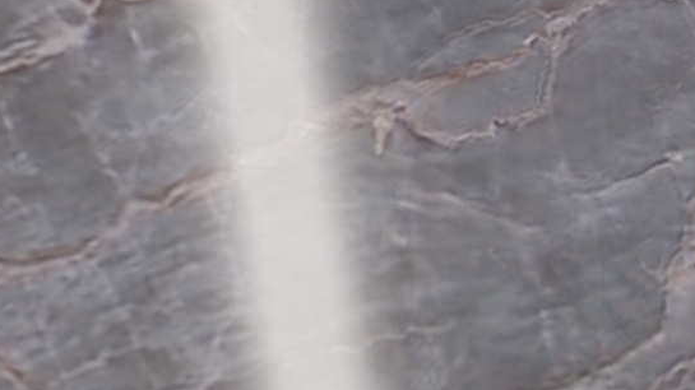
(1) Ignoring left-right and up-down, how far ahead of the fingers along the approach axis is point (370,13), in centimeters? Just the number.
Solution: 14.8
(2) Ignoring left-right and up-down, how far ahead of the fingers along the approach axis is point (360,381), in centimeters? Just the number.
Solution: 10.3
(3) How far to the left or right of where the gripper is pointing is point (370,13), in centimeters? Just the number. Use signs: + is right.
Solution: +2.3
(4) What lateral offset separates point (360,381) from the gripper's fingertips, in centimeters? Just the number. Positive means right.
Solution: +2.0
